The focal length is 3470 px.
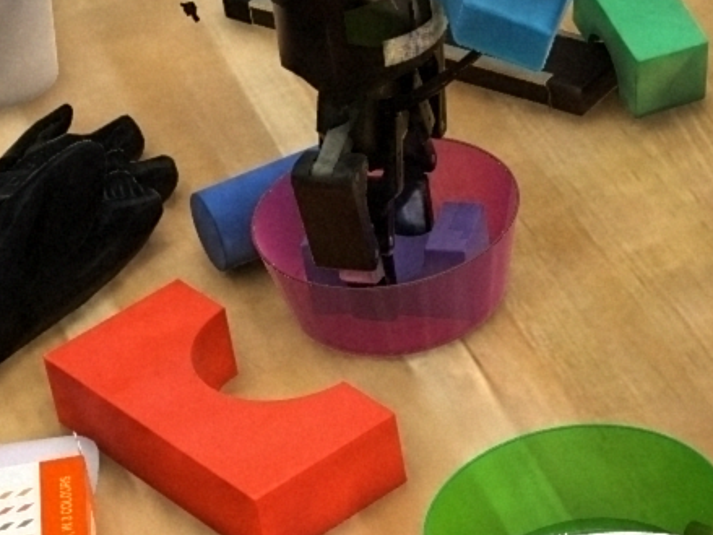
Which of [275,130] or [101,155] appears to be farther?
[275,130]

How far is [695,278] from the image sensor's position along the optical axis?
1.531 m

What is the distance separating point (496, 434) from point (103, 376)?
16.9 cm

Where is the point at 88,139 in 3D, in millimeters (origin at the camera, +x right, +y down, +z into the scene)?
(-128, -61, 1651)

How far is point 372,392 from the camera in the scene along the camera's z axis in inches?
58.92

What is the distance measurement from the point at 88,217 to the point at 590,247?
0.227 metres

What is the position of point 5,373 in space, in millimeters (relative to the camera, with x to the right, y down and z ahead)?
(-157, 47, 1548)

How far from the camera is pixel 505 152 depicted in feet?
5.368

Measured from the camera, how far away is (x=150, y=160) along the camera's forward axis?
1.633 m

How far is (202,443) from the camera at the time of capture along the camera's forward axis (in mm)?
1423

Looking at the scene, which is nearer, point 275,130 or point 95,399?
point 95,399

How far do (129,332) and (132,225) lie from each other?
107 millimetres

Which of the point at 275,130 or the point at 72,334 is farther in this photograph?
the point at 275,130

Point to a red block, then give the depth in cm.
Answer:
(285,504), 140.1 cm

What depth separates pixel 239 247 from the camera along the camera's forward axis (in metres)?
1.570

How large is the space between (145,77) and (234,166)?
0.104 m

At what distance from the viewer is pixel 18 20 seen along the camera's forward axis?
1.706m

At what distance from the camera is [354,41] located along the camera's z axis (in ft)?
4.700
